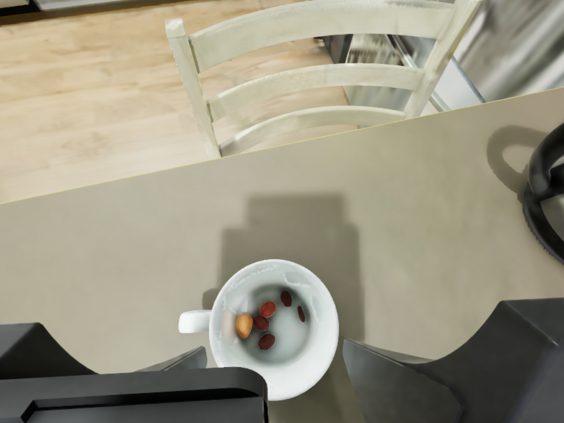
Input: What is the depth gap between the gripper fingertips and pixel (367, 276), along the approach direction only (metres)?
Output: 0.114 m.
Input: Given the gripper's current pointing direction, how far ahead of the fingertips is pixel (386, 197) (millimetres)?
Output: 176 mm.
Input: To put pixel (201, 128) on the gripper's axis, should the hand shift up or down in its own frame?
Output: Up.
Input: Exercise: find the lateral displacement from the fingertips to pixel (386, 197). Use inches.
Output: 5.2 in right.
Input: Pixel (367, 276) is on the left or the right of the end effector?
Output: Right.
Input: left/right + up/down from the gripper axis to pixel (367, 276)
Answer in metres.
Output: 0.098 m right, 0.042 m down.
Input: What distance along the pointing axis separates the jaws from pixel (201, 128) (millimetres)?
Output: 370 mm.
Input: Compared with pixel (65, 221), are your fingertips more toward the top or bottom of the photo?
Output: Bottom.
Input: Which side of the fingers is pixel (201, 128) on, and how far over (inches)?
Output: 4.3 in left.
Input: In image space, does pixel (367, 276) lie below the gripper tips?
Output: No.
